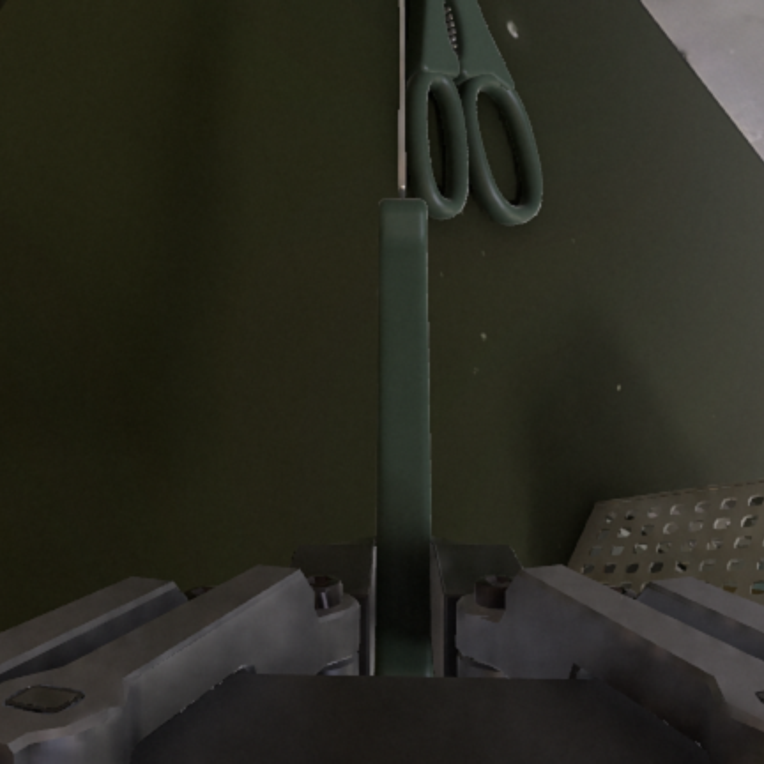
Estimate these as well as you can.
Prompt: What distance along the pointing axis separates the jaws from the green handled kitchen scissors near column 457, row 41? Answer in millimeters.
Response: 168 mm forward.

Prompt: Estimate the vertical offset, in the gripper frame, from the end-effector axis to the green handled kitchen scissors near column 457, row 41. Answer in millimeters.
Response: You'd move 158 mm up.

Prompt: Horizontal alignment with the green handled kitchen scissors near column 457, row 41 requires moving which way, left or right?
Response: Right, that's it.

